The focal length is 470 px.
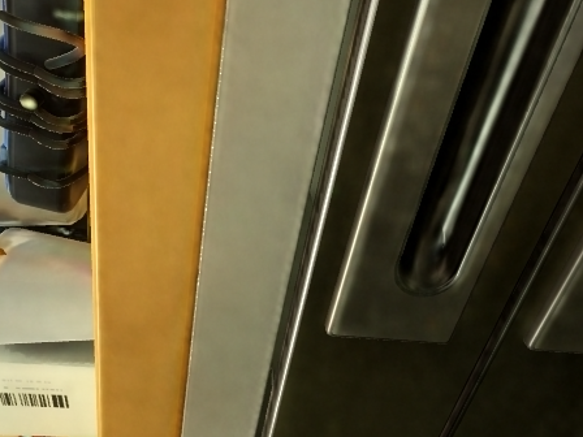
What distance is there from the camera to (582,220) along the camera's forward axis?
169 mm

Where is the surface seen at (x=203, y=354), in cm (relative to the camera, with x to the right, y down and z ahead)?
(-3.6, 5.6, 19.5)

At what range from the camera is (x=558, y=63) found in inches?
5.18

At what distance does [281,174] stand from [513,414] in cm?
17.2

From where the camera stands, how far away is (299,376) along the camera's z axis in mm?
197

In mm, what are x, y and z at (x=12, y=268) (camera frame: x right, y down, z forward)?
(-170, 31, 297)

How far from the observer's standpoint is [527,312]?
191mm

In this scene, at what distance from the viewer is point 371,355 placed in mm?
194

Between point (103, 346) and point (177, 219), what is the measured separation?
2.63 inches

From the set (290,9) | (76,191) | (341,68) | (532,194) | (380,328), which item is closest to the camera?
(290,9)

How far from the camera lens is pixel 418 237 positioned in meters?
0.18

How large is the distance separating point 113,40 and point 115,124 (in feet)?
0.08

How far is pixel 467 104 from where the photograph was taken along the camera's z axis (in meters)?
0.15

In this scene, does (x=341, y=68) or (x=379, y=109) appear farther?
(x=341, y=68)

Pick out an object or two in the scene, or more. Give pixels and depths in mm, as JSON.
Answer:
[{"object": "white pen cup", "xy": [20, 302], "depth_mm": 295}]

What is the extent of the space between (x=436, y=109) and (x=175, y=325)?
12.5 centimetres

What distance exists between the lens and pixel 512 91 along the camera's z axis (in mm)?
146
